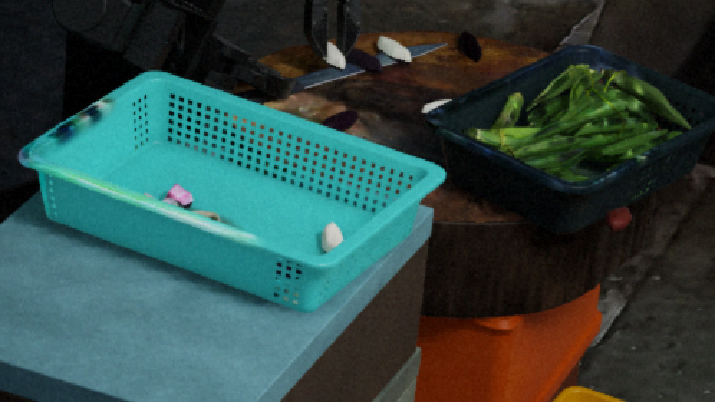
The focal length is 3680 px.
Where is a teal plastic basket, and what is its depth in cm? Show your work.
Location: (109, 185)
Endpoints: (50, 129), (394, 246)
Size in the image = √((394 - 50)² + (246 - 129)²) = 363 px
Real size ≈ 43.5 cm
Distance = focal length · real size / size in the image = 3680 · 43.5 / 363 = 441.0 cm
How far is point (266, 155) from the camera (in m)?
4.720
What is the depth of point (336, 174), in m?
4.460
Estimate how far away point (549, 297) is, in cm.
469.9
